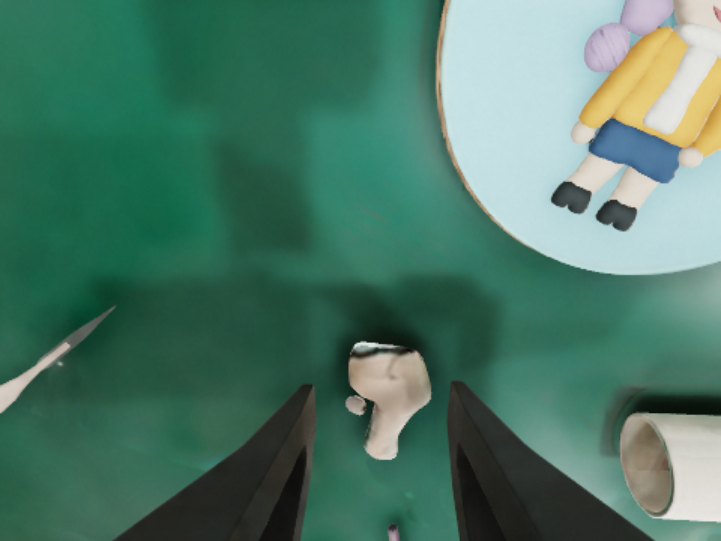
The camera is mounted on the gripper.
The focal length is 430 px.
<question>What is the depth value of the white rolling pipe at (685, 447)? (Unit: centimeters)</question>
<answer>Maybe 10.1 cm.</answer>
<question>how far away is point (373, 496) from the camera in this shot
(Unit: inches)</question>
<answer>Point (373, 496) sits about 5.6 in away.</answer>
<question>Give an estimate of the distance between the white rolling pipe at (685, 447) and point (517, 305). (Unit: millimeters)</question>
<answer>Roughly 51 mm.</answer>
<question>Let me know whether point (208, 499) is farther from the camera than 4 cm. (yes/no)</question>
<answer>yes</answer>
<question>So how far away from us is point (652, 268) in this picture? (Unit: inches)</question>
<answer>The depth is 3.9 in.</answer>
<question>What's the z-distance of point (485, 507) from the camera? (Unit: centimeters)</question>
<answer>Estimated at 9.1 cm.</answer>
